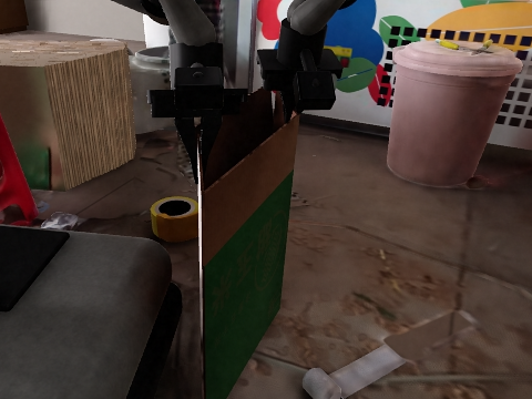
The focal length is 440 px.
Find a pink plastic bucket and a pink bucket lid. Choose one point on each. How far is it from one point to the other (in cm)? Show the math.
Pink plastic bucket: pixel (457, 132), depth ≈ 106.7 cm
Pink bucket lid: pixel (421, 59), depth ≈ 104.8 cm
Gap in the image plane ≈ 19.7 cm
Depth gap = 106.7 - 104.8 = 1.9 cm
Straight-line distance = sqrt(gap in the image plane^2 + depth gap^2) = sqrt(19.7^2 + 1.9^2) = 19.8 cm
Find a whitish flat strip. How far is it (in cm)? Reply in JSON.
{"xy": [356, 375], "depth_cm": 63.4}
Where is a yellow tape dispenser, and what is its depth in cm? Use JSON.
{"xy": [170, 222], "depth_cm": 91.3}
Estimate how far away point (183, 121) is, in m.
0.442
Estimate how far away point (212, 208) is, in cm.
40.0
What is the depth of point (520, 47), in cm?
113.9
